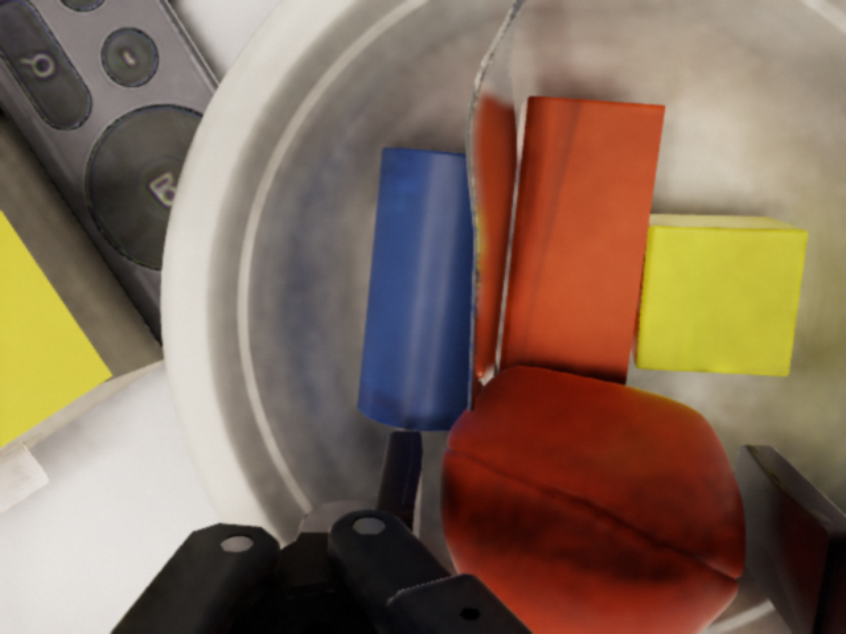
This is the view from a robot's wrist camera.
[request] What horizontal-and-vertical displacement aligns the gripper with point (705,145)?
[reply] 0.034 metres to the right and 0.066 metres up to line up with point (705,145).
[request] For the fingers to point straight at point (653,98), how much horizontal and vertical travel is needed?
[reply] Shift it 0.021 metres to the right and 0.077 metres up.
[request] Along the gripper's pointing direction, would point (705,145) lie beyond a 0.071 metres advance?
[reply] no
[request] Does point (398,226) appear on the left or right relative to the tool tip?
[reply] Left.
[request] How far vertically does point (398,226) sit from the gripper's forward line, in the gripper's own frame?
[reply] 0.051 metres up in the tool frame.
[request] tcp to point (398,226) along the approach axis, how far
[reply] I'd say 0.008 metres.
